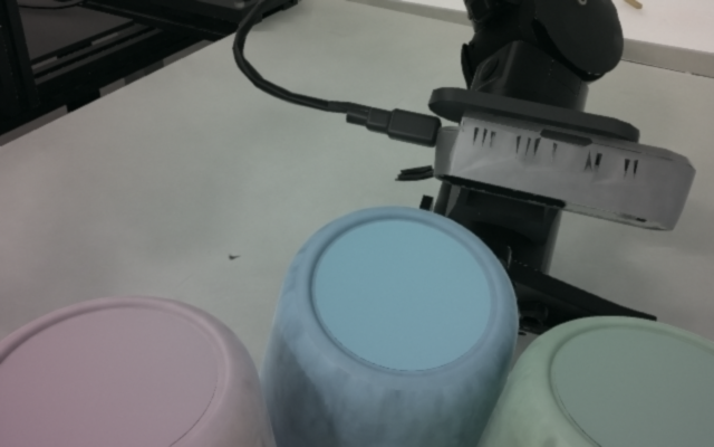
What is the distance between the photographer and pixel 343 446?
157 mm

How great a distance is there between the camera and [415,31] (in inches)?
28.23

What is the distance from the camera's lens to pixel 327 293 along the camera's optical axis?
15.5cm

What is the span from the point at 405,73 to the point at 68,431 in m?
0.539

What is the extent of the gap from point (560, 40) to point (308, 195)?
0.186 m

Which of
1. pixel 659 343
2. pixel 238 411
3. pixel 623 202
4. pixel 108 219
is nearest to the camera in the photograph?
pixel 238 411

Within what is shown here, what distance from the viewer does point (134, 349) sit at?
13.8cm

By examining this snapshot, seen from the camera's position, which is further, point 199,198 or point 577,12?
point 199,198

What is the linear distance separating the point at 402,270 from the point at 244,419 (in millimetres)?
52

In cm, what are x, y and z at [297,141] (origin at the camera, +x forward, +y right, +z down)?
(50.7, -4.3, -5.9)

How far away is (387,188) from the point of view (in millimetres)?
459

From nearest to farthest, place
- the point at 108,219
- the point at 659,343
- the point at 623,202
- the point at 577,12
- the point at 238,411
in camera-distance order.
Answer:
the point at 238,411 < the point at 659,343 < the point at 623,202 < the point at 577,12 < the point at 108,219

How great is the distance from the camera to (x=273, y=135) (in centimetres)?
51.2

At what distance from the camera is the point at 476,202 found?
285 mm

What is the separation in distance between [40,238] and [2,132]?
25.3 centimetres

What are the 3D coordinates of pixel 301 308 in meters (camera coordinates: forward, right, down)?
(0.152, -0.012, 0.018)

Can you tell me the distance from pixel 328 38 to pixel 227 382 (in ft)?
1.953

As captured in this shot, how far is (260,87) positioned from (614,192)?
0.135 meters

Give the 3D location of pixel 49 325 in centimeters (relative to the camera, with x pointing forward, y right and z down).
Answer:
(14.3, -6.2, 2.1)

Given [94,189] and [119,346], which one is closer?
[119,346]

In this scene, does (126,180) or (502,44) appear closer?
(502,44)

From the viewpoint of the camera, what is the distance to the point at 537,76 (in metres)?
0.324

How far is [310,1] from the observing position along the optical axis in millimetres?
783
